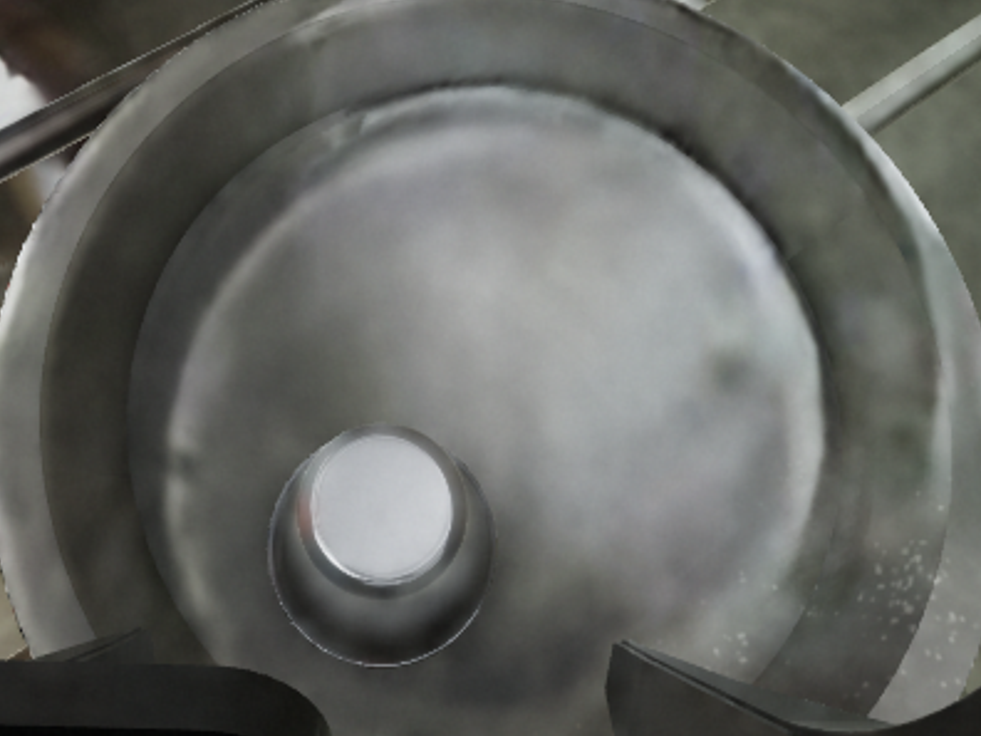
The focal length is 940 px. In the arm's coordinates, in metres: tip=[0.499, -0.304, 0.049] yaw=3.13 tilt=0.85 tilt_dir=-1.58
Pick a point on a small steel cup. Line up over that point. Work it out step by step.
Small steel cup: pixel (343, 576)
Spot straight below the gripper: (384, 644)
Error right in the picture ~ -0.009 m
Error up in the picture ~ 0.014 m
Picture right, in the arm's axes = (cos(yaw), sin(yaw)) = (cos(3.13), sin(3.13)) = (-1.000, 0.012)
Picture up, in the arm's axes = (-sin(yaw), cos(yaw)) = (-0.012, -1.000)
Move = error right * picture right + error up * picture up = -0.009 * (-1.000, 0.012) + 0.014 * (-0.012, -1.000) = (0.009, -0.014) m
New position = tip + move = (0.499, -0.304) + (0.009, -0.014) = (0.508, -0.318) m
Distance to move = sqrt(0.009**2 + (-0.014)**2) = 0.017 m
Lined up before the move (within 0.02 m)? 0.017 < 0.02, so yes
